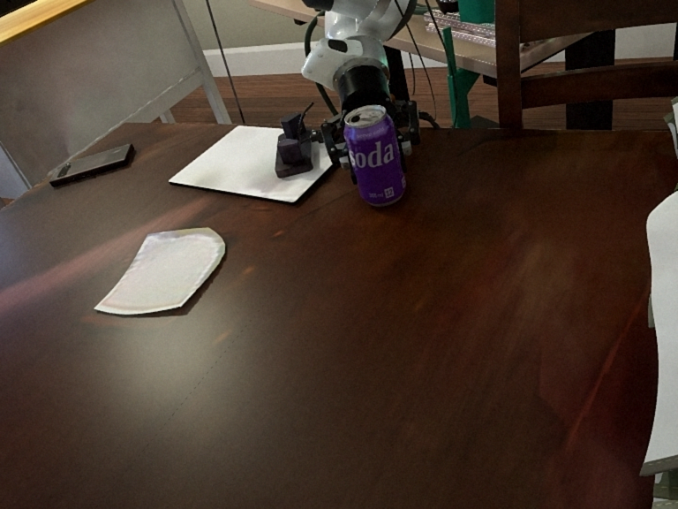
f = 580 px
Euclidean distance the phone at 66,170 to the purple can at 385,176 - 741 millimeters
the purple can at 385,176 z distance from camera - 761 millimeters
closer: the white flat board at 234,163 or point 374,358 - point 374,358
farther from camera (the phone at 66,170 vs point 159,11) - point 159,11
